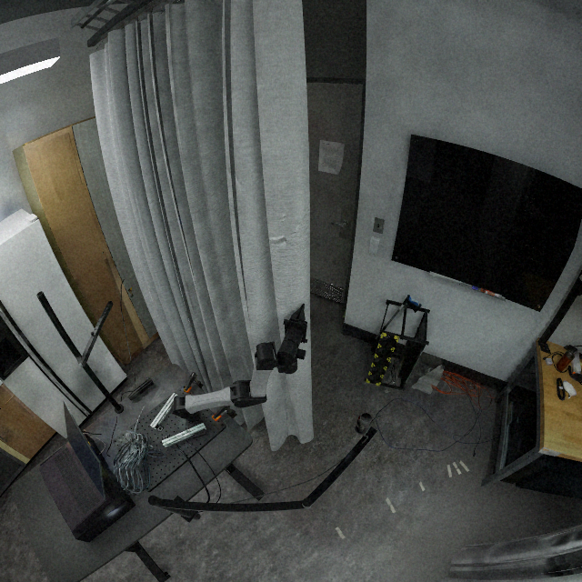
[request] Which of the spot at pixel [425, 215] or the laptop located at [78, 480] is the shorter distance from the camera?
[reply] laptop located at [78, 480]
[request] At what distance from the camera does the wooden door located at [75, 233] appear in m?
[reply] 1.62
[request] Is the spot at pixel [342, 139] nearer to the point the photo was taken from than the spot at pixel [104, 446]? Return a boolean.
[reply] false
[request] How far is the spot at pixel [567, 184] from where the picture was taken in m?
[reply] 1.01
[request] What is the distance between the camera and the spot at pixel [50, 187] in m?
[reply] 1.34
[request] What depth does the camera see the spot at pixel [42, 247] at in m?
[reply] 1.32
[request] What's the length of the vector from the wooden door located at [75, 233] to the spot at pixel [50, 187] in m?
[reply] 0.39
